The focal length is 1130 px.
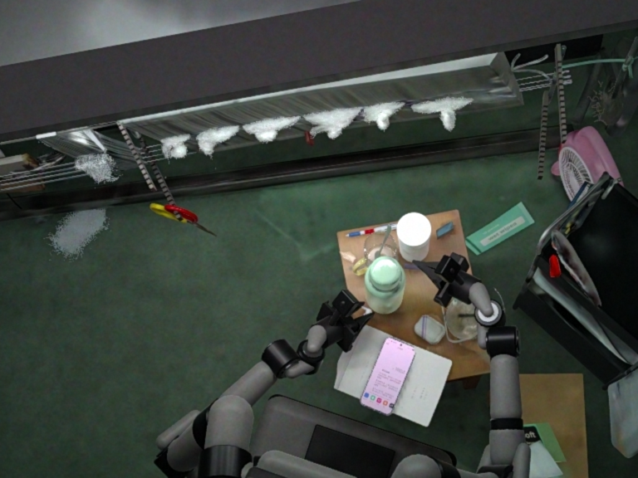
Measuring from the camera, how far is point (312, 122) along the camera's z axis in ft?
7.486

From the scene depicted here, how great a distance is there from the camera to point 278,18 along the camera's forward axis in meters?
1.682

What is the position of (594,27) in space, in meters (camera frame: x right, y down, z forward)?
(0.400, -0.307, 1.639)

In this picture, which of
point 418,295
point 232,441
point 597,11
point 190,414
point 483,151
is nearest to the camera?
point 597,11

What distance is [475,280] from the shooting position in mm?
2263

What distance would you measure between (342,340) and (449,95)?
557 mm

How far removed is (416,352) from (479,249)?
0.610 meters

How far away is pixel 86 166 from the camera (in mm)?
2286

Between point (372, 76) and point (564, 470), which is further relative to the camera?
point (564, 470)

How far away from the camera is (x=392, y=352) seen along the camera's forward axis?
7.937 feet

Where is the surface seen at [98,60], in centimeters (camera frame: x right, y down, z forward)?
(-33.1, -26.8, 169.2)

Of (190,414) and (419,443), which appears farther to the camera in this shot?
(419,443)

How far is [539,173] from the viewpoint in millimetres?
2325

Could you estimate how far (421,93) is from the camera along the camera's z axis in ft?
7.316

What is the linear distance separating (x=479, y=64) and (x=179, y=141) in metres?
0.620

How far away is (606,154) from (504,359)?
0.746 m

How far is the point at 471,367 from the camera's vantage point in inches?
95.11
